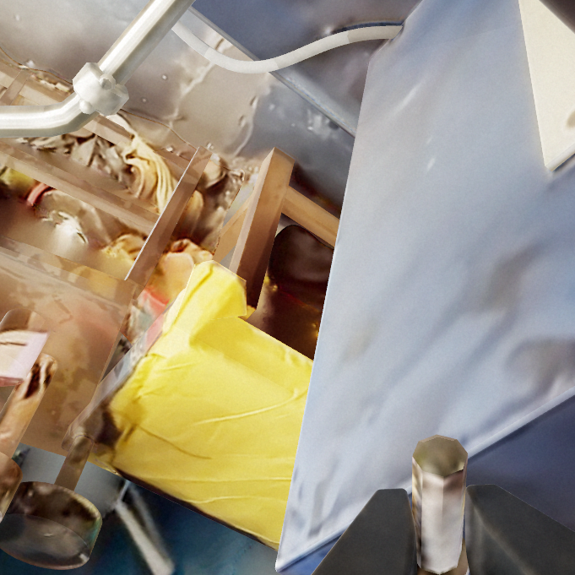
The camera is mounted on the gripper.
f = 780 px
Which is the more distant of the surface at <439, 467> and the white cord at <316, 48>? the white cord at <316, 48>
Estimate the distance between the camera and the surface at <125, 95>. about 170 millimetres
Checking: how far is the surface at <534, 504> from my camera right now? about 140 millimetres
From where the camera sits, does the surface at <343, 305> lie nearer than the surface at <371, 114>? yes
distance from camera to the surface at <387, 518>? about 91 millimetres
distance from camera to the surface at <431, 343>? about 166 millimetres
